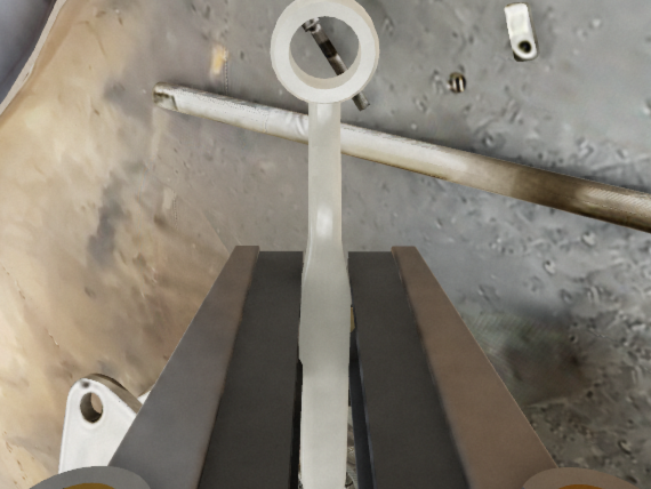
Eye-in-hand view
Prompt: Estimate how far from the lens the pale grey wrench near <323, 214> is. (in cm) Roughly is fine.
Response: 10 centimetres

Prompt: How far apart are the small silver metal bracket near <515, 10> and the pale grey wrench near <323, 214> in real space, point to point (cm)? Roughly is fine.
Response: 17 centimetres

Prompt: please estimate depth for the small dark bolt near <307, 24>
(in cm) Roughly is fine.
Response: 28 centimetres

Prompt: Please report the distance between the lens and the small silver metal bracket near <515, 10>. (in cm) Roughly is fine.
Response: 23 centimetres

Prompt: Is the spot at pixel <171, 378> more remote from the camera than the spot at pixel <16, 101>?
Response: No

